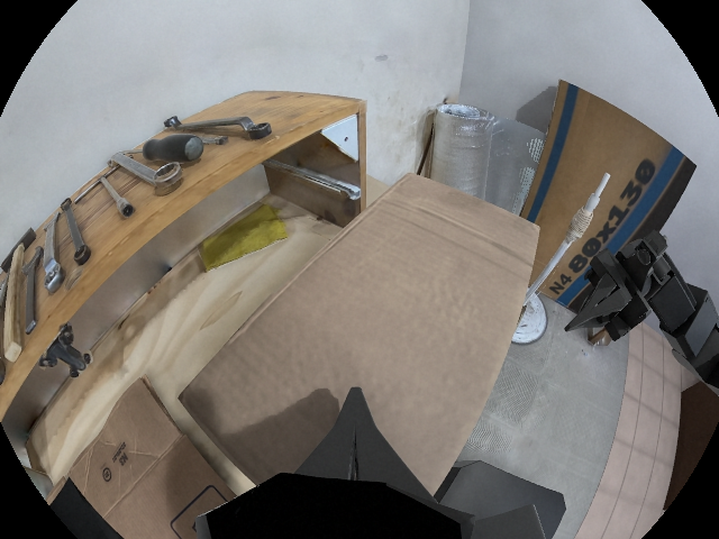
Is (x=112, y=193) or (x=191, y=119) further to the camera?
(x=191, y=119)

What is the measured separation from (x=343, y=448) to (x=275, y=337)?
4.29 inches

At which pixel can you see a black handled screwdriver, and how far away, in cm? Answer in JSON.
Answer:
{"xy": [185, 149], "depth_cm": 21.1}

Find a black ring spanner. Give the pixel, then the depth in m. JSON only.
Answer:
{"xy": [79, 259], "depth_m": 0.141}

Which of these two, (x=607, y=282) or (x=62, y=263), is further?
(x=607, y=282)

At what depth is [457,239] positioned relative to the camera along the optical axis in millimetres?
222

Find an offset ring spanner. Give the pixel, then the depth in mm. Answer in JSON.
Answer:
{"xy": [173, 121], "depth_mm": 325}

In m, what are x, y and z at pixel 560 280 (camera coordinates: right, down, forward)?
(1.313, 0.070, 1.421)

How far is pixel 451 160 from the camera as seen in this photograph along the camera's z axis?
3.915ft

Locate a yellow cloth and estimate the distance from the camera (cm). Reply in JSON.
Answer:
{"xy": [234, 236], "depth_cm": 54.6}

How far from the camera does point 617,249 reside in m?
1.036

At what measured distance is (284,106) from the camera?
0.341m

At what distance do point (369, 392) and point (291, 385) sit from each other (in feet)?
0.152

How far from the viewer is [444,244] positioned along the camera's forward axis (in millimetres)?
218

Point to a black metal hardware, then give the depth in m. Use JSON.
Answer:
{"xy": [73, 362], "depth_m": 0.138}

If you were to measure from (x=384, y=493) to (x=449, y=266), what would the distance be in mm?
202

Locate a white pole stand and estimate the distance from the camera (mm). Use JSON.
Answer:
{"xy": [529, 322], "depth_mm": 1410}

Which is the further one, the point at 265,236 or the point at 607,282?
the point at 265,236

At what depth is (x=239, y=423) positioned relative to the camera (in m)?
0.131

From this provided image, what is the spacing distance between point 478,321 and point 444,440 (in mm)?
83

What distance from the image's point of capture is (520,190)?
1354 mm

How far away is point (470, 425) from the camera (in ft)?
0.420

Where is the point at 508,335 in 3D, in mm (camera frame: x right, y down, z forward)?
(103, 45, 162)
